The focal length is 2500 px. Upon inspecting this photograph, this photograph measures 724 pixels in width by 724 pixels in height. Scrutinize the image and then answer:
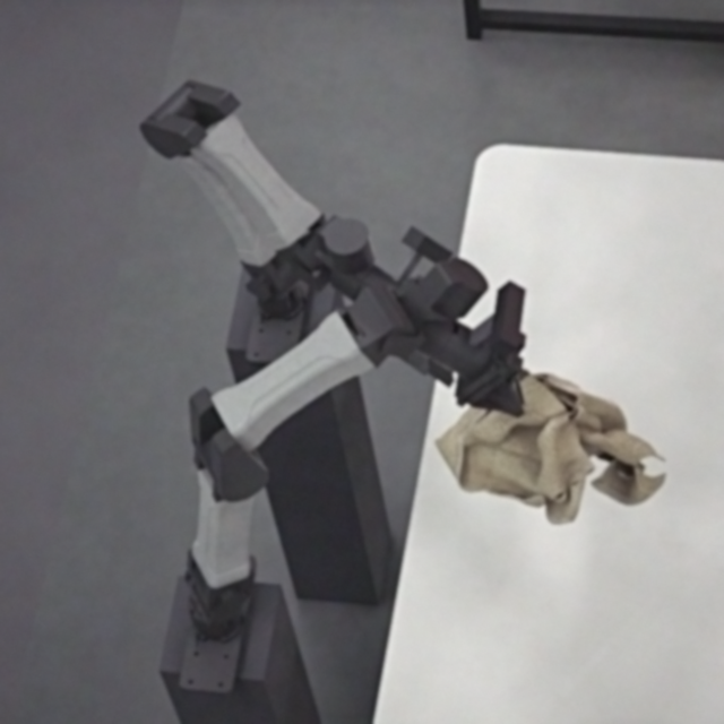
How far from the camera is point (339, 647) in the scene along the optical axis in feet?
13.566

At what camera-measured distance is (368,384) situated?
4.400 meters

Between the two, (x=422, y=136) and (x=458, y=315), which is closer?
(x=458, y=315)

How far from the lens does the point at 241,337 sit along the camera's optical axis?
3.536m

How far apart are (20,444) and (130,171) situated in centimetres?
60.5

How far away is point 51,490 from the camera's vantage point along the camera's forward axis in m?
4.348

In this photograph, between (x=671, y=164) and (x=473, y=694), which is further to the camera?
(x=671, y=164)

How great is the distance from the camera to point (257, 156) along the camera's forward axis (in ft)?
10.698

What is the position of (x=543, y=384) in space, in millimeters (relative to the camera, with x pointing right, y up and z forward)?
(226, -27, 3121)

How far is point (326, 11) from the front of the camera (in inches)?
191.30

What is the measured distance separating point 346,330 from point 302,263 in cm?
40.7

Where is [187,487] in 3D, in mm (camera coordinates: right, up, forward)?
(-302, -216, 4325)

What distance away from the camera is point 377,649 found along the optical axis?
412.6cm

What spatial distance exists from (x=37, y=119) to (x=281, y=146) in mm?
480

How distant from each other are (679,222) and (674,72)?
119.7cm

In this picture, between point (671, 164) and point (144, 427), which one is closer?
point (671, 164)

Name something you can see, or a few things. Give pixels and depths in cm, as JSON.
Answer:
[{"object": "brown towel", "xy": [553, 455], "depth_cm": 305.8}]

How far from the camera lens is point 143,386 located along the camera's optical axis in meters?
4.443
